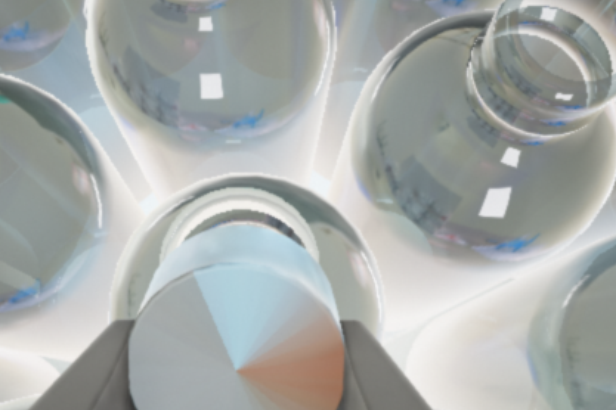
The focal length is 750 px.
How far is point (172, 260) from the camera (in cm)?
10.1
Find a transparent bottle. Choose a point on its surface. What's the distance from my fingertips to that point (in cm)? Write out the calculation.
Where the fingertips would meet: at (238, 353), depth ≈ 10.3 cm
Transparent bottle: at (433, 134), depth ≈ 15.3 cm
Forward = object depth − fingertip depth = 15.3 − 10.3 = 5.0 cm
Right of the fingertips ≈ 3.8 cm
Down from the fingertips ≈ -3.4 cm
Distance = √(forward² + right² + down²) = √(5.0² + 3.8² + (-3.4)²) = 7.1 cm
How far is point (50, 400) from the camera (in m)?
0.076
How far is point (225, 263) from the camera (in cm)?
9.0
